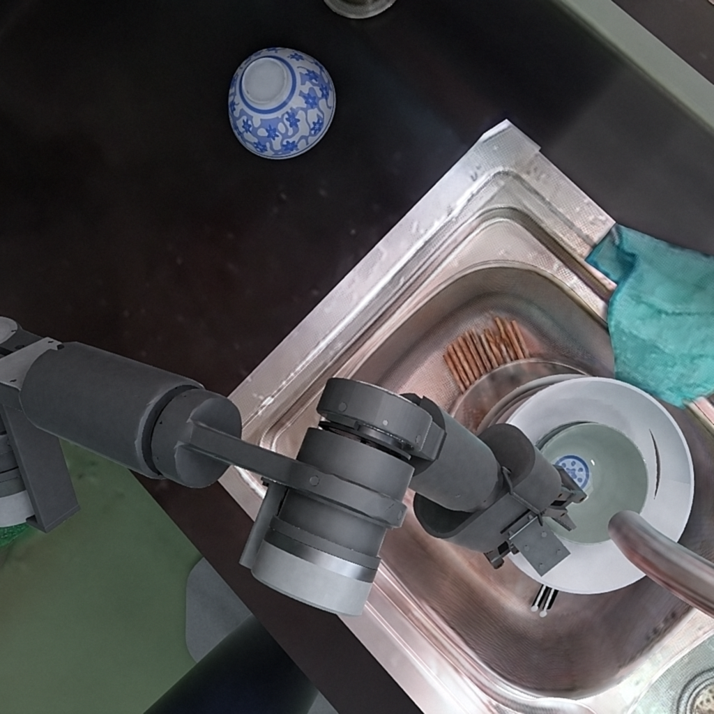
The range from the camera to the steel faucet spout near (x=625, y=526) is 400mm.
The distance from the camera to point (x=499, y=358) is 817mm.
The actual distance between the steel faucet spout near (x=625, y=526) and point (x=326, y=102) is close to 486mm.
Point (x=684, y=411) appears at a camera distance of 654mm.
Measured point to point, point (x=450, y=567) and point (x=684, y=411) are 316mm apart.
